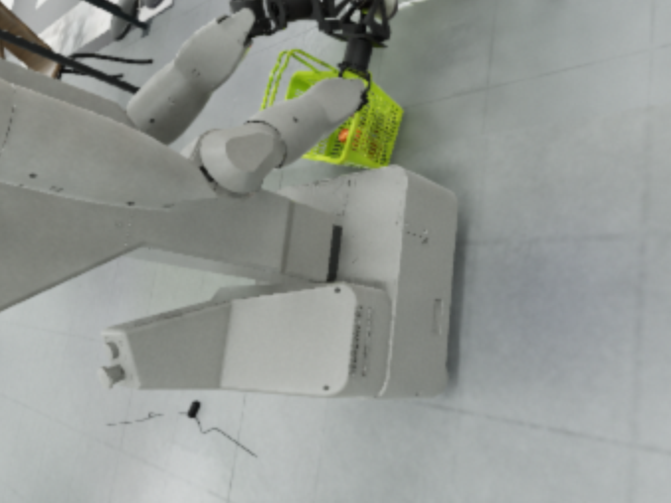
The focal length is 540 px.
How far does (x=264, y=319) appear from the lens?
42.53 inches

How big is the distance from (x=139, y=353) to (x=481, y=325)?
27.05 inches

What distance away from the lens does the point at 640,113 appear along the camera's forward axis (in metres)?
1.008

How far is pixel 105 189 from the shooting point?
0.764 meters

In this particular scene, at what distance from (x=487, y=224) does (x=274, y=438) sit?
92.5 centimetres

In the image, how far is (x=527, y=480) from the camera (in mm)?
1051

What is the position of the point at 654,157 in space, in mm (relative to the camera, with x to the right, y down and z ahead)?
(643, -188, 970)

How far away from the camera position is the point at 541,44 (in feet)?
4.033

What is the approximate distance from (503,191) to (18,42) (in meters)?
1.991

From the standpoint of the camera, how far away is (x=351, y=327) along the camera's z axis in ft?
3.381

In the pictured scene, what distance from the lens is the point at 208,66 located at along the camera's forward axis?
106.9cm

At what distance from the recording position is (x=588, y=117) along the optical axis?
3.598 feet

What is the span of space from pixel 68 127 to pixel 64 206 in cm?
20.0

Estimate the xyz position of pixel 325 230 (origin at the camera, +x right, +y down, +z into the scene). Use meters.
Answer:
(0.000, -0.045, 1.211)

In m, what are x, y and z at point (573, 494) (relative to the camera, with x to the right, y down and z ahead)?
(0.468, 0.469, 0.974)

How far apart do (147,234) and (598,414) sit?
86.7 cm

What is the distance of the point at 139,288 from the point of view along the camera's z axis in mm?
2575
